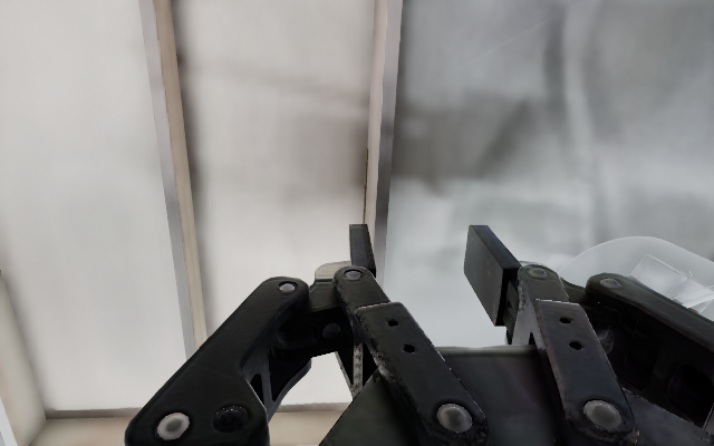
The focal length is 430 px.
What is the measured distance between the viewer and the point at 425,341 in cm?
9.0

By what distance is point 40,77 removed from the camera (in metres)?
0.18

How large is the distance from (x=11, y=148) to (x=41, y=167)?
0.045 ft

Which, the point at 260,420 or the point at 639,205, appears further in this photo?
the point at 639,205

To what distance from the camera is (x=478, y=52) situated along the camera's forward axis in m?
0.19

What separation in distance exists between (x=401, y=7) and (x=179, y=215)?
0.400 feet

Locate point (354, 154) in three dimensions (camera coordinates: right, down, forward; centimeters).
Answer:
(-0.1, -3.3, 20.6)

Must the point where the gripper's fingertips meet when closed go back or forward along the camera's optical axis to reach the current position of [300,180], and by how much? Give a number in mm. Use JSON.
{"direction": "forward", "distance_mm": 36}

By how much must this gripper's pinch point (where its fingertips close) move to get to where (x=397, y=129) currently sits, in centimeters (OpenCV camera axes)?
(-0.4, -5.3, 3.2)

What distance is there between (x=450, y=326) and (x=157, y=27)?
0.668ft

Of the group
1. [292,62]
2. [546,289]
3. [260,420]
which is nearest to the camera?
[260,420]

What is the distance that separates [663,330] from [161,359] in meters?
0.23

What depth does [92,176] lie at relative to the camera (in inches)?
7.88

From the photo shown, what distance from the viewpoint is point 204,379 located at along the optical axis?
0.09 metres

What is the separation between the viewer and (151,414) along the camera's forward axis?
0.08 m

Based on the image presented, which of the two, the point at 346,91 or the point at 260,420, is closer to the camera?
the point at 260,420

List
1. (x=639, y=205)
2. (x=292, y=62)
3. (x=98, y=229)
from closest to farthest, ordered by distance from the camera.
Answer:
(x=292, y=62), (x=98, y=229), (x=639, y=205)

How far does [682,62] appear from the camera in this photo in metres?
0.20

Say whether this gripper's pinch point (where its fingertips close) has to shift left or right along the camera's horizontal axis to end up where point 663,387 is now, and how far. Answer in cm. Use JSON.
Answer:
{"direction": "right", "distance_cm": 5.3}

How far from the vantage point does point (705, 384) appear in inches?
4.13

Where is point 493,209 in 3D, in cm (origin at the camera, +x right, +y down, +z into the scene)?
(7.1, -0.7, 22.4)

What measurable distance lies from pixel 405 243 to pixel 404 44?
0.10 m

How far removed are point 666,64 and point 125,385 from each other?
0.33 m

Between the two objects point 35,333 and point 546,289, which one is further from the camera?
point 35,333

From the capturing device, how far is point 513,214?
0.23 metres

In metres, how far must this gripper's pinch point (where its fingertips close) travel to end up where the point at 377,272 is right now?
0.04

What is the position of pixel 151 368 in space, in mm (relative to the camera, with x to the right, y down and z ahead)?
(-115, 81, 243)
